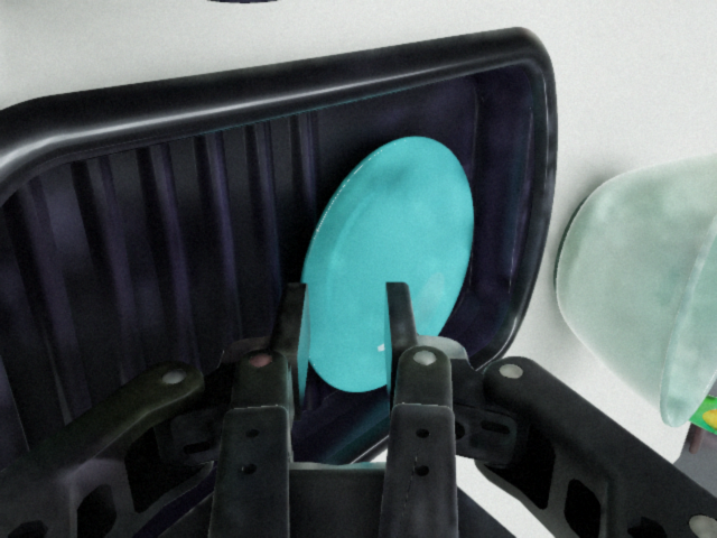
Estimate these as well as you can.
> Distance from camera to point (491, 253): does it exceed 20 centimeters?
Yes.
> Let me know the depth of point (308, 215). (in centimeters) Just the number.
21.7
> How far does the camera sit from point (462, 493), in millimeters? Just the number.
110
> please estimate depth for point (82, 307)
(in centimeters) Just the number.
16.9
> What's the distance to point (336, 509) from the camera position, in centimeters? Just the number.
10.7
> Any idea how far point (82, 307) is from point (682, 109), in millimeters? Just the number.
463
